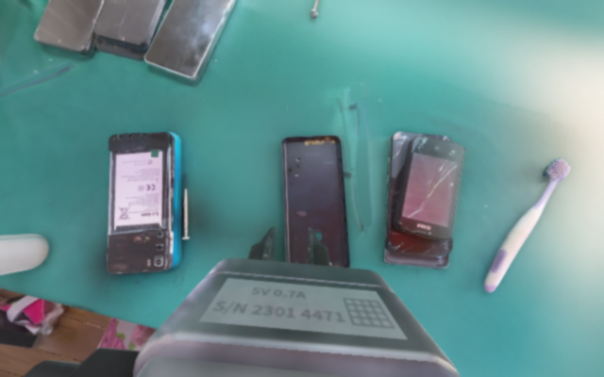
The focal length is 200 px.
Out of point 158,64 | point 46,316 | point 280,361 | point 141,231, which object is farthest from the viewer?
point 46,316

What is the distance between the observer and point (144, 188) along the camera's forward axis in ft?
0.779

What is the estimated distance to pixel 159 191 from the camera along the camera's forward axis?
237 millimetres

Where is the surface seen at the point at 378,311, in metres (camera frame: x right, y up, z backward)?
(0.012, -0.019, -0.031)

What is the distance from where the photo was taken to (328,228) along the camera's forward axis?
0.251 meters

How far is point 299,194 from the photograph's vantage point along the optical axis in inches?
10.08

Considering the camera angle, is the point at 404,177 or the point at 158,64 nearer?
the point at 404,177

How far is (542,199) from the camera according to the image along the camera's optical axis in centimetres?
24.6

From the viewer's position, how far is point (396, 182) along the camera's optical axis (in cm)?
24.5

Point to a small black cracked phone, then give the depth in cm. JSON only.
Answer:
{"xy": [427, 206], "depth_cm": 22.9}

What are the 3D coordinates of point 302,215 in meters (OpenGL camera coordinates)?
(0.001, -0.034, -0.253)

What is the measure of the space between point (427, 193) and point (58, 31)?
20.69 inches

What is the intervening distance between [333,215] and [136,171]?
24.5cm

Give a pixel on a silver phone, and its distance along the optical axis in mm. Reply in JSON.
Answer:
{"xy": [192, 40], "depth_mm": 270}

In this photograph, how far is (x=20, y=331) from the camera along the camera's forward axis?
0.533 metres

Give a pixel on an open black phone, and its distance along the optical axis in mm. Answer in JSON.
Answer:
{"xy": [147, 188], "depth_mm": 237}

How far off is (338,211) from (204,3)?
1.110 ft

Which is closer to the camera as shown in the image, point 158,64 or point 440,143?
point 440,143

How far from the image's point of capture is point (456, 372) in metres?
0.024

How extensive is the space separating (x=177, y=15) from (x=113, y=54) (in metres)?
0.105
